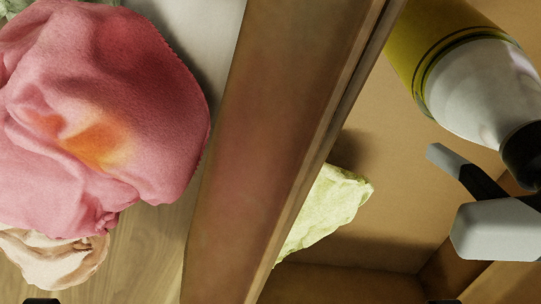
Query: How much is the distance from the point at (184, 103) to the point at (226, 78)? (Unit: inches)
Result: roughly 2.2 in
Query: I'm trying to figure out if the point at (128, 291) or the point at (184, 103) is closer to the camera. Which?
Result: the point at (184, 103)
Query: what is distance of the point at (412, 180) to the camera
(Unit: inches)
Result: roughly 19.7 in
